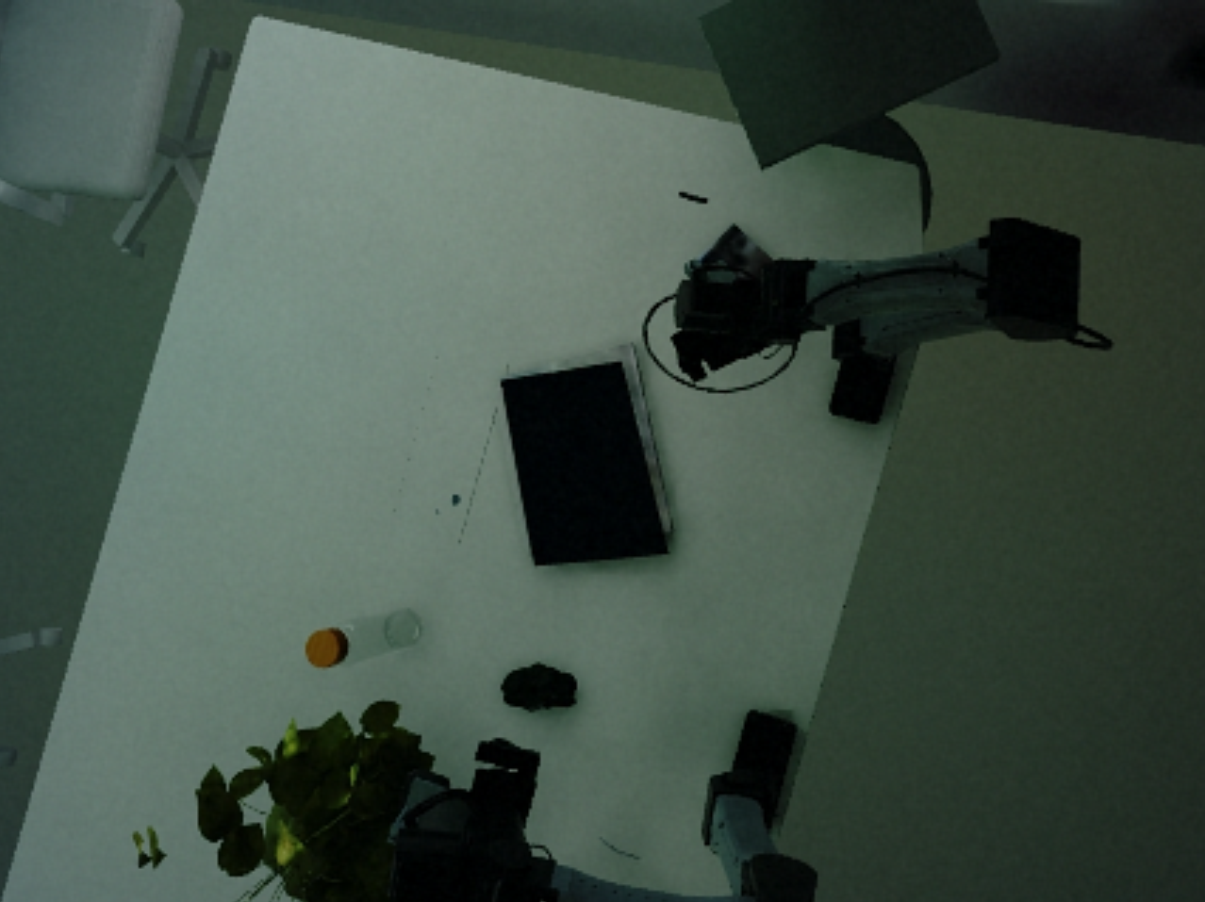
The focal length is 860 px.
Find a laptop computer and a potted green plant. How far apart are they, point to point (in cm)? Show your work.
Laptop computer: pixel (581, 504), depth: about 124.7 cm
Potted green plant: pixel (338, 784), depth: about 106.7 cm
Difference in the image plane: about 44.6 cm
Depth difference = 124.7 - 106.7 = 18.0 cm
Distance = sqrt(difference in the image plane^2 + depth difference^2) = sqrt(44.6^2 + 18.0^2) = 48.1 cm
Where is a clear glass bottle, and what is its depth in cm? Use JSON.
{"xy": [383, 631], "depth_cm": 119.8}
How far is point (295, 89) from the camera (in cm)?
144.2
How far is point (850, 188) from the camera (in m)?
1.22
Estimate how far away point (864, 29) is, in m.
1.10
